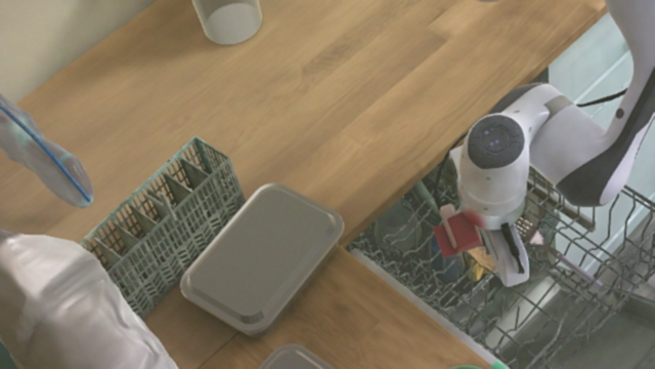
the plastic zip bag seen at x=47, y=167 z distance from camera - 1.62 meters
the cutlery basket seen at x=189, y=208 camera range - 1.54 meters
estimated depth of the dishwasher rack seen at x=506, y=295 - 1.79 meters
the spot at pixel x=487, y=179 depth (from camera) - 1.30 meters
the spot at pixel x=560, y=180 camera distance - 1.32 meters
the spot at pixel x=34, y=226 z-depth - 1.64 meters
the spot at pixel x=301, y=298 depth - 1.49 meters
the spot at pixel x=616, y=223 depth value - 2.37 meters
